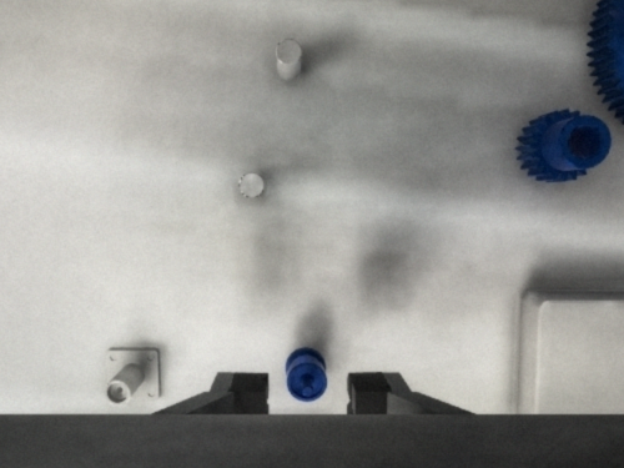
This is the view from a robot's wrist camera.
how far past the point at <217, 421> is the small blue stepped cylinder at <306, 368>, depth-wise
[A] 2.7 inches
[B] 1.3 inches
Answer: A
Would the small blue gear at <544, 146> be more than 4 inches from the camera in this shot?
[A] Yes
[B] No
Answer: A
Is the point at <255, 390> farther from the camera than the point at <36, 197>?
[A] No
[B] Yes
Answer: A
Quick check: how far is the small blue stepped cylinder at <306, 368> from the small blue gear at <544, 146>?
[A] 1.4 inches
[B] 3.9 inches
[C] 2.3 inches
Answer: B
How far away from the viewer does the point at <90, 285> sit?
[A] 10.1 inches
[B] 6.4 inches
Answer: B
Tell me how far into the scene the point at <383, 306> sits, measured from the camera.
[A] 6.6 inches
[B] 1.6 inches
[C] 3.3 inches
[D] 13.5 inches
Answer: A
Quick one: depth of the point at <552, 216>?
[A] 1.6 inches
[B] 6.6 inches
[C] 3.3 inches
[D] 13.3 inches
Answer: B
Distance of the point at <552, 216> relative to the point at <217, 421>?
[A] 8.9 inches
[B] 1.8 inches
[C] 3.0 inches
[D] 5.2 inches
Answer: D
